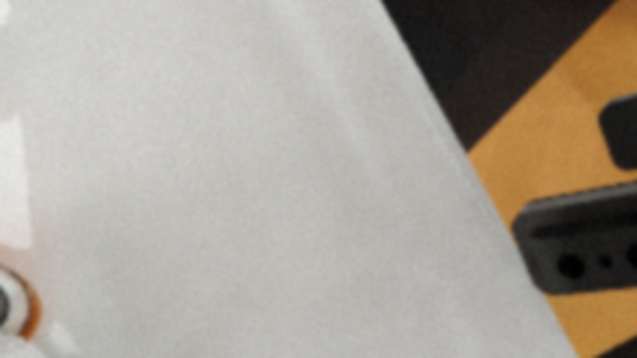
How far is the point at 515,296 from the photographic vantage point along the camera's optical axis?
16.62 inches

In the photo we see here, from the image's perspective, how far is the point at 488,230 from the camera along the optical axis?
0.44 metres

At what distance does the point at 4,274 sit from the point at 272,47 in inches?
8.45

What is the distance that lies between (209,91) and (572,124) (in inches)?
59.09

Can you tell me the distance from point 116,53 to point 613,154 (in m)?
0.42

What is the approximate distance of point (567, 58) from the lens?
1988mm

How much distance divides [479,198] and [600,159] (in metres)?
1.50

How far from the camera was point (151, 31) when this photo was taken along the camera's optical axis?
1.817 ft

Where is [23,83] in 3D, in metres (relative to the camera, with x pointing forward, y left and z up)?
(0.541, 0.191, 0.063)

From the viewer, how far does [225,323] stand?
484mm

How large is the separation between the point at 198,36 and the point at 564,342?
323 mm

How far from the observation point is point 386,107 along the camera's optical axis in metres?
0.48

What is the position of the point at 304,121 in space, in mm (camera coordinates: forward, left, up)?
(495, 7, 37)

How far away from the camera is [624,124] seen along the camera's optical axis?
0.21 metres

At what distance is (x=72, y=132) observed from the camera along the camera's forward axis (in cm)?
53.8

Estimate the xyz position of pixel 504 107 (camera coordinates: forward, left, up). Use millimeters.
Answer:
(836, -216, 83)

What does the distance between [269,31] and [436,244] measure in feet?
0.61

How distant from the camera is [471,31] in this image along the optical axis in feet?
2.27
